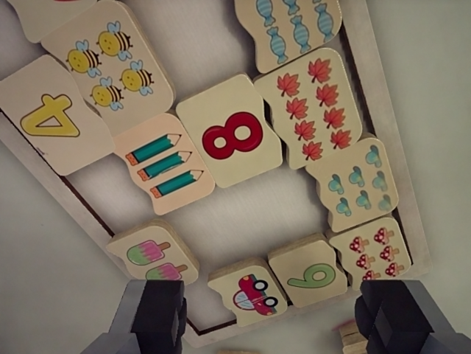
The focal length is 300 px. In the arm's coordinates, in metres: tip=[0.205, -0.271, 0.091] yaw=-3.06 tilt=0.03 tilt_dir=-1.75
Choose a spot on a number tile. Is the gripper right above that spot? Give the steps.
Number tile: pixel (291, 263)
Where the gripper would land: (259, 210)
Offset right in the image ~ 0.014 m
Offset up in the image ~ -0.024 m
Image right, in the arm's axes = (cos(yaw), sin(yaw)) = (cos(-3.06), sin(-3.06)) = (-0.997, -0.082)
Image up, in the arm's axes = (-sin(yaw), cos(yaw)) = (0.082, -0.997)
Move = offset right * image right + offset up * image up = 0.014 * (-0.997, -0.082) + (-0.024) * (0.082, -0.997) = (-0.016, 0.023) m
Target = tip + move = (0.205, -0.271) + (-0.016, 0.023) = (0.189, -0.248) m
Length of the move = sqrt((-0.016)**2 + 0.023**2) = 0.028 m
Lined up (within 0.02 m)? 0.028 >= 0.02, so no
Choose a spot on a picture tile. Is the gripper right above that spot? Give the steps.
Picture tile: pixel (311, 104)
Where the gripper would land: (259, 210)
Offset right in the image ~ 0.014 m
Offset up in the image ~ 0.046 m
Image right, in the arm's axes = (cos(yaw), sin(yaw)) = (cos(-3.06), sin(-3.06)) = (-0.997, -0.082)
Image up, in the arm's axes = (-sin(yaw), cos(yaw)) = (0.082, -0.997)
Move = offset right * image right + offset up * image up = 0.014 * (-0.997, -0.082) + 0.046 * (0.082, -0.997) = (-0.010, -0.047) m
Target = tip + move = (0.205, -0.271) + (-0.010, -0.047) = (0.195, -0.318) m
Length of the move = sqrt((-0.010)**2 + (-0.047)**2) = 0.048 m
Lined up (within 0.02 m)? 0.048 >= 0.02, so no
